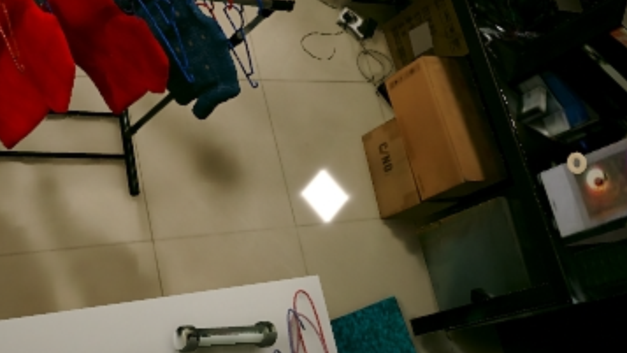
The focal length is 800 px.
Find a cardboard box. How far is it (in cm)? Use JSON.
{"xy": [429, 102], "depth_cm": 295.5}
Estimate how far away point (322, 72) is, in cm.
333.8
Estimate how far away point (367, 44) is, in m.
3.542
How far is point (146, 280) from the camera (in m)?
2.590
